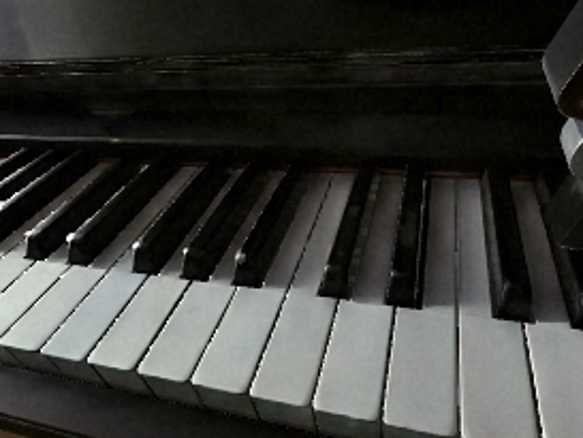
In this image, the depth of the point at (150, 180) is roughly 257 mm.
From the lens, the point at (319, 238) is about 203 mm away.
From the viewpoint of this photo, the point at (73, 236) is 216 mm away.
